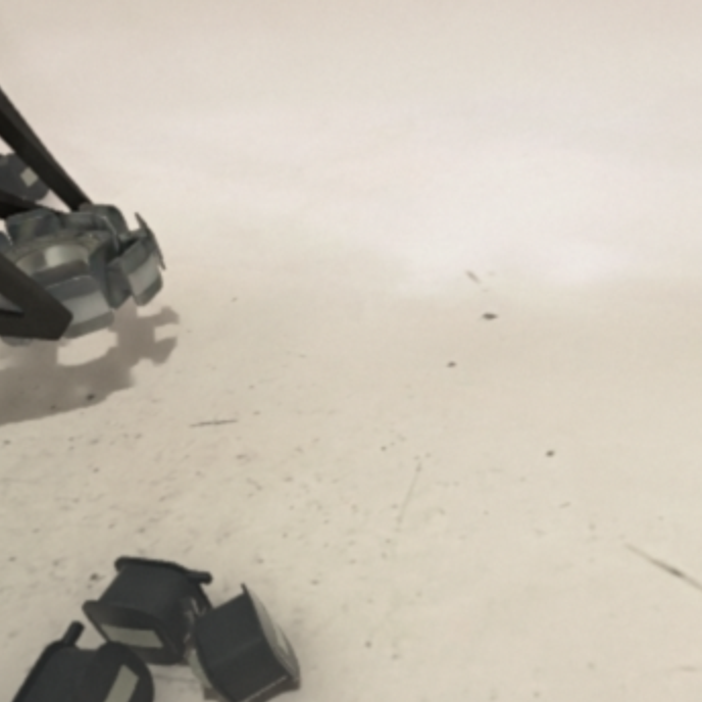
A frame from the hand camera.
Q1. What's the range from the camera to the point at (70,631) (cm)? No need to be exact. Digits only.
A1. 23

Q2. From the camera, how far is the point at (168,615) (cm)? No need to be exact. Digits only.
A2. 23

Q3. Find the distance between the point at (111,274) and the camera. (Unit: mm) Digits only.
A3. 346

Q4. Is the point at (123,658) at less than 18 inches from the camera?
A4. Yes.

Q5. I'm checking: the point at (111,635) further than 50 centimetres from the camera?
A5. No.

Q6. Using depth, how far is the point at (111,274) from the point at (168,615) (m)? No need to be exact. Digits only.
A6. 0.17

